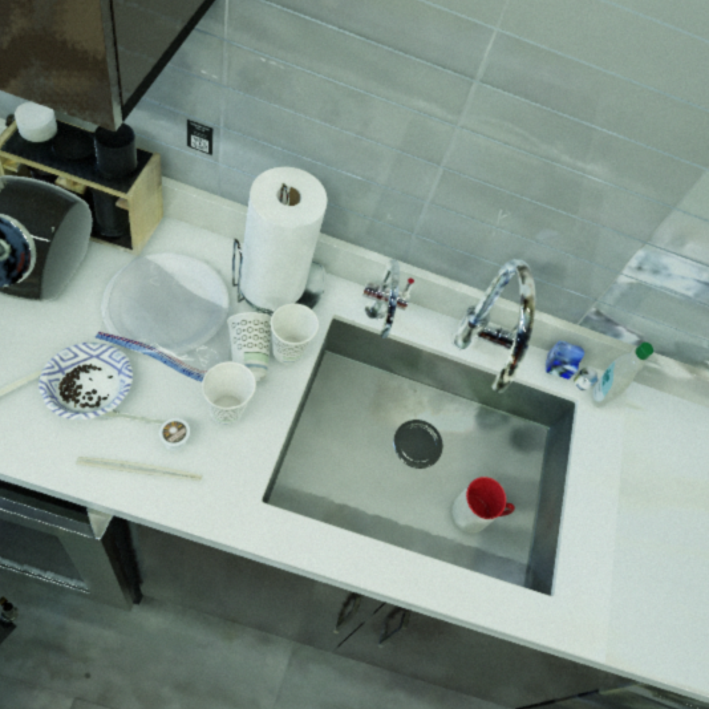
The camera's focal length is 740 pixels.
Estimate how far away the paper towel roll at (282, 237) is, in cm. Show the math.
Physical size ≈ 13.2 cm
Edges: (244, 233), (317, 242)
Apparent size = √((317 − 244)² + (242 − 233)²) = 74 px
Distance = focal length × physical size / apparent size = 740 × 13.2 / 74 = 132.0 cm
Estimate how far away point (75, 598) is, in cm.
189.2
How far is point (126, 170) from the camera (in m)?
1.379
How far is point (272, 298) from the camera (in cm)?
145.7
